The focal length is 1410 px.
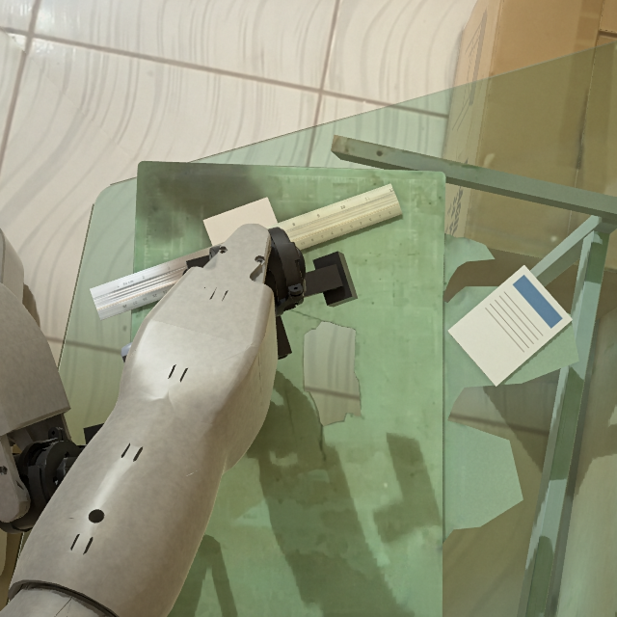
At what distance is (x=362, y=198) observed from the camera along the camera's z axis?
1.360 metres

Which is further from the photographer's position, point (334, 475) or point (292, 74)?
point (292, 74)

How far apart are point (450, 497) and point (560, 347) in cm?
18.0

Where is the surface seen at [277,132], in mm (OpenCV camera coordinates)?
(-47, -266, 2138)

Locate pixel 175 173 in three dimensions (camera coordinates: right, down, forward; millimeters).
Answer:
(-127, -130, 1356)

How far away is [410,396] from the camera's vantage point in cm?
133.4

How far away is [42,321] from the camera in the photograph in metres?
2.065

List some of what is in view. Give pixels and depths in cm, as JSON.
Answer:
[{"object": "white printed paper", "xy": [526, 313], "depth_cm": 135.6}, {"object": "ruler", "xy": [309, 234], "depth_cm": 134.9}]

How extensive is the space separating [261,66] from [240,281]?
1.170m

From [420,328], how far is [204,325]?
38.1cm

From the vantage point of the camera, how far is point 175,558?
0.917 m

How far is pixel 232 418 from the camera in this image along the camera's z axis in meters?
0.986

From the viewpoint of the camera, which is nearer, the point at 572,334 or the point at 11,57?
the point at 572,334

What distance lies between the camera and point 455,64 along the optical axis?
7.135 feet

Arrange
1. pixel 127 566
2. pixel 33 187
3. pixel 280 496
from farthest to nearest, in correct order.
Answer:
1. pixel 33 187
2. pixel 280 496
3. pixel 127 566

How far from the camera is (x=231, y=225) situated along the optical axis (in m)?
1.349

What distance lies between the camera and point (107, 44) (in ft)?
7.032

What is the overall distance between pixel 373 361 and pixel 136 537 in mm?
481
